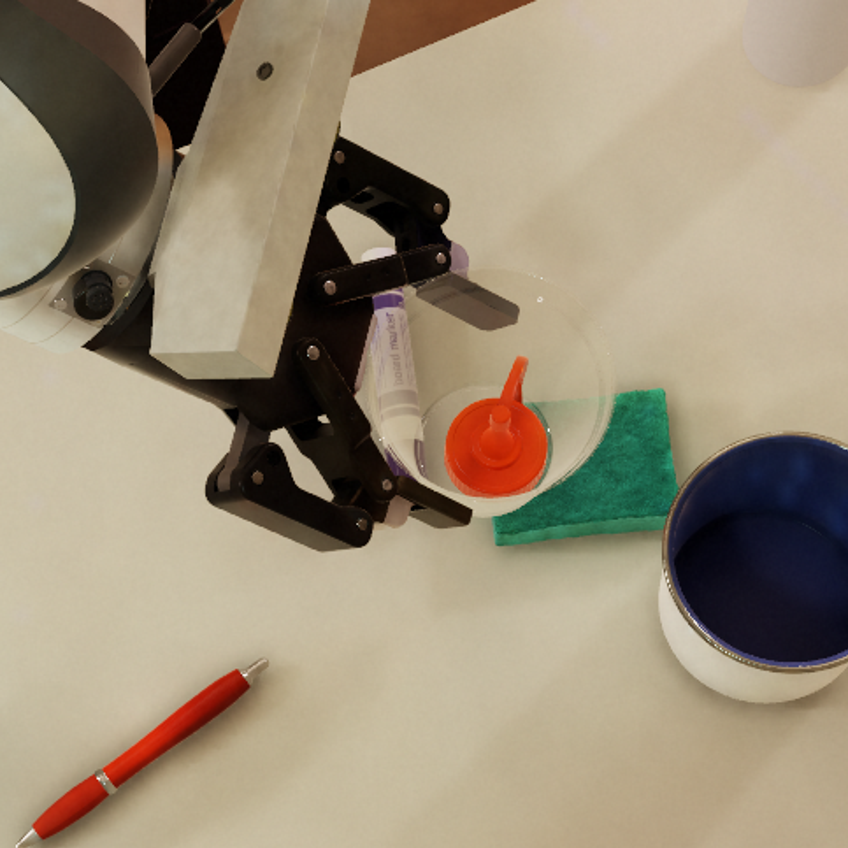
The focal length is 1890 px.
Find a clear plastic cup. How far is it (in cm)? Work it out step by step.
Location: (436, 323)
Endpoints: (405, 298), (577, 470)
Apparent size = √((577 - 405)² + (470 - 298)²) = 243 px
True size ≈ 9.1 cm
Distance = focal length · true size / apparent size = 1890 · 9.1 / 243 = 70.8 cm
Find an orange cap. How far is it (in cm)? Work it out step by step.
Location: (494, 452)
Endpoints: (446, 443), (538, 420)
Apparent size = √((538 - 446)² + (443 - 420)²) = 95 px
True size ≈ 3.8 cm
Distance = focal length · true size / apparent size = 1890 · 3.8 / 95 = 75.6 cm
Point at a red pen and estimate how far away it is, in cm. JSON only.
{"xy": [71, 808], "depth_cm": 82.2}
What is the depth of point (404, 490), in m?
0.704
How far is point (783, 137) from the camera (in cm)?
85.9
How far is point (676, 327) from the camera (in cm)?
84.6
